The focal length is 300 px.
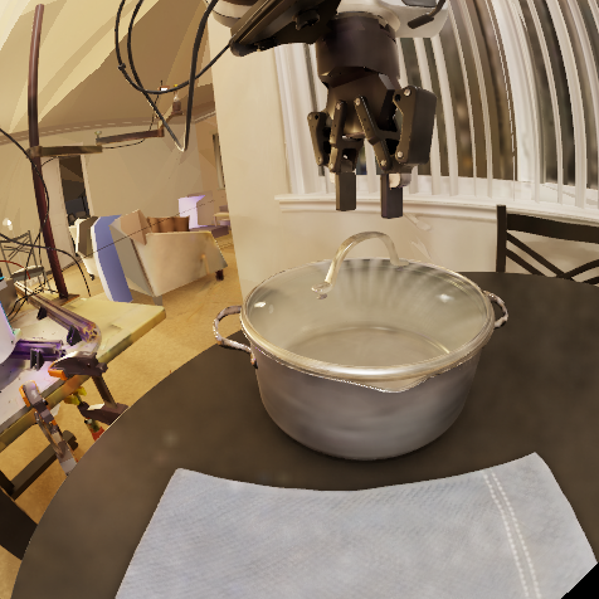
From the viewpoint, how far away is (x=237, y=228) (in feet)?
4.644

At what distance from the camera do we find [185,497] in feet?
0.622

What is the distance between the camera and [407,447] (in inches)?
8.73

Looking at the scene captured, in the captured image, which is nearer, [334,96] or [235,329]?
[334,96]

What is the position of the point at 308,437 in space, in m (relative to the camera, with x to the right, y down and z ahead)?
(0.009, 0.119, 0.238)

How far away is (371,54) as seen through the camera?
169 mm

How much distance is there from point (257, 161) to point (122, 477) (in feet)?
4.049

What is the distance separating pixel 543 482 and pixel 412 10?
0.404 m

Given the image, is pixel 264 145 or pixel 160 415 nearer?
pixel 160 415

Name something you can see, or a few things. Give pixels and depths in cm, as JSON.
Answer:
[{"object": "chair", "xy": [584, 232], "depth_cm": 53.6}, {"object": "glass lid", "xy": [448, 316], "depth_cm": 21.7}, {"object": "silver pot", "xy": [365, 410], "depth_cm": 20.1}]

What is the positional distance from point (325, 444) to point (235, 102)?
1.358 m

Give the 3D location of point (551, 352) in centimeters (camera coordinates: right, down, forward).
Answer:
(35.9, 8.6, 31.6)

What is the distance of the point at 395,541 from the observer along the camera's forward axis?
0.518 ft

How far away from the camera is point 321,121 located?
0.253m

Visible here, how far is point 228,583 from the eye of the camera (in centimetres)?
13.4

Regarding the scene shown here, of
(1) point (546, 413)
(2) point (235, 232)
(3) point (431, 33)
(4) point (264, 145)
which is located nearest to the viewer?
(3) point (431, 33)

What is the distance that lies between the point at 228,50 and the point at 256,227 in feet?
2.862

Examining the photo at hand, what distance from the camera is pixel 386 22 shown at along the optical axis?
16.9cm
